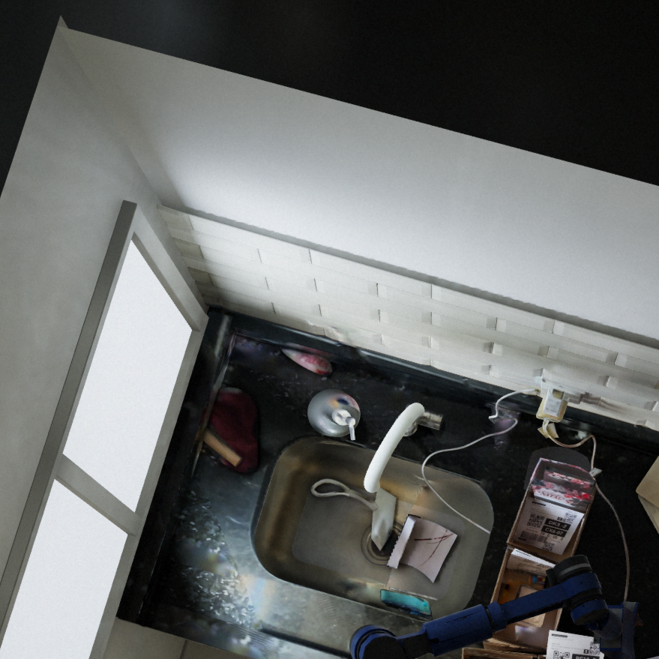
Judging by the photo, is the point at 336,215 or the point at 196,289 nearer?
the point at 336,215

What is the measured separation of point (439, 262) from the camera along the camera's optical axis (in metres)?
4.027

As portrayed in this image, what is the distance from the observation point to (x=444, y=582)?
4.998 meters

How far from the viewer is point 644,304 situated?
3889 mm

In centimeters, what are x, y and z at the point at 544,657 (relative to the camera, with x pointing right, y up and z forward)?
(39.6, -60.5, 468.5)

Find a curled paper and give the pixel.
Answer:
[426,541]

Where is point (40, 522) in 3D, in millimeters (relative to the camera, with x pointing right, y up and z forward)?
(-442, -296, 3885)

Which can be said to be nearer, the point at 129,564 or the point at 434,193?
the point at 434,193

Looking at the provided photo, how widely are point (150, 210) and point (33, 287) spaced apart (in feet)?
2.056

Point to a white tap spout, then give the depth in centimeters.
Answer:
[387,452], 447.2 centimeters

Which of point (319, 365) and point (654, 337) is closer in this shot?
point (654, 337)

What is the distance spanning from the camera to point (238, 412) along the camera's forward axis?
4896 millimetres

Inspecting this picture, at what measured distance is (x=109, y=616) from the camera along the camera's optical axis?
15.299 feet

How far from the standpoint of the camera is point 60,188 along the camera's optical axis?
3.552 meters

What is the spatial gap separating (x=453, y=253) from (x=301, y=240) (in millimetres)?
343

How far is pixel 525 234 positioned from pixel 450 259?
1.083ft

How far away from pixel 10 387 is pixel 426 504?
1.606 meters

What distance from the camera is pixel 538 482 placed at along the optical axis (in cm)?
470.6

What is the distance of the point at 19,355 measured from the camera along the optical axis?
11.750 ft
